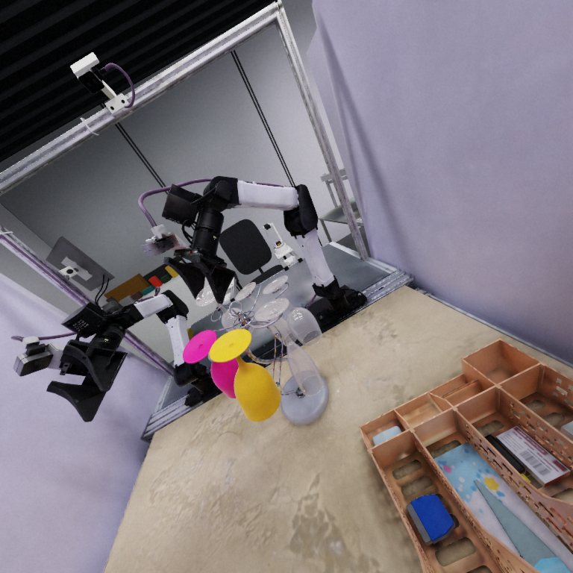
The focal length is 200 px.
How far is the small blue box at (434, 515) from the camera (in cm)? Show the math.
Real span: about 5.2 cm
Opposite edges: (416, 526), (446, 509)
Span in the image = sqrt((446 - 416)^2 + (526 - 509)^2) = 34 px
Depth = focal length * real span / span in the image = 200 * 5.2 / 34 = 30.6 cm
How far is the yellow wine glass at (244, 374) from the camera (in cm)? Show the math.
Real span: about 18.3 cm
Opposite edges: (224, 334), (267, 418)
Span in the image = sqrt((267 - 224)^2 + (418 - 334)^2) = 94 px
Depth = focal length * real span / span in the image = 200 * 18.3 / 94 = 38.9 cm
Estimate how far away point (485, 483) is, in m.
0.307
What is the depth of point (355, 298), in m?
0.779
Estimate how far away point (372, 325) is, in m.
0.671
